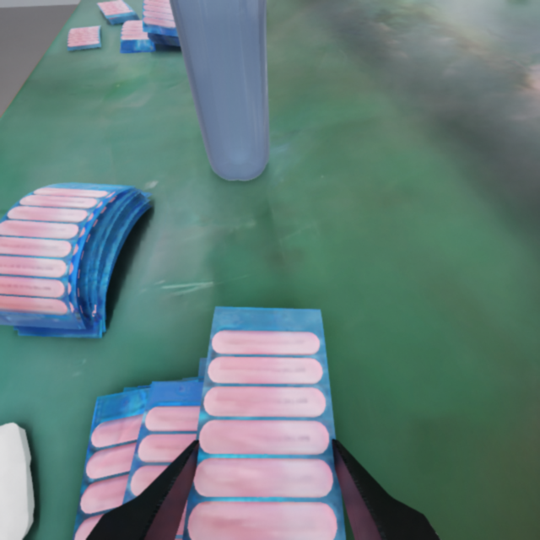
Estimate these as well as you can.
the depth at the blue packet at (x=82, y=42) in millimeters? Answer in a sentence. -> It's roughly 367mm from the lens.
Camera-to-translucent bottle at (x=207, y=35) range in millimeters? Answer in a sentence. -> Its depth is about 119mm.
Find the depth of point (x=109, y=415). Answer in millimeters. Answer in a sentence. -> The depth is 111mm.
Find out if point (x=94, y=294) is farther than 210mm from the camera
Reply YES or NO. -> NO
